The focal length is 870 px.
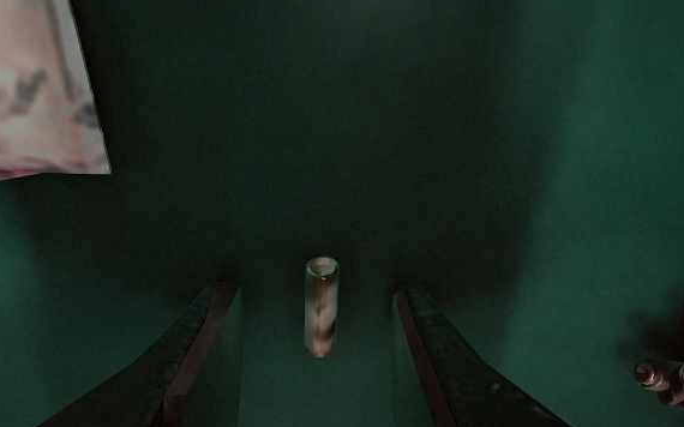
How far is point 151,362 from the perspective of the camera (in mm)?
108

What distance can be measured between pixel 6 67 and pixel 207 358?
0.152ft

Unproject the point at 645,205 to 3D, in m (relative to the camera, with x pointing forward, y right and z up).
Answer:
(0.137, 0.048, 0.001)

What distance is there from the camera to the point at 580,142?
12.9cm

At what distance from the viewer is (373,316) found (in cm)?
15.4

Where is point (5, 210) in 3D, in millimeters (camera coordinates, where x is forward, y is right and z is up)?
(138, -53, 0)

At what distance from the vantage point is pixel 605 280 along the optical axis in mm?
148

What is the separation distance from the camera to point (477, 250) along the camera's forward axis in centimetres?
14.4

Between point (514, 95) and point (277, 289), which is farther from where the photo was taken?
point (277, 289)

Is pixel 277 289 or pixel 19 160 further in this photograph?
pixel 277 289

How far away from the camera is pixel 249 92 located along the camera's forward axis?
12.4 centimetres

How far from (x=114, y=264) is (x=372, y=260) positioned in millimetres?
43

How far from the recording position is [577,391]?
0.169 meters

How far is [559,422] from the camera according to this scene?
0.295ft

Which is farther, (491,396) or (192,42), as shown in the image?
(192,42)

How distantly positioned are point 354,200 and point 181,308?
3.9 cm

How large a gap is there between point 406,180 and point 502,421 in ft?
0.170
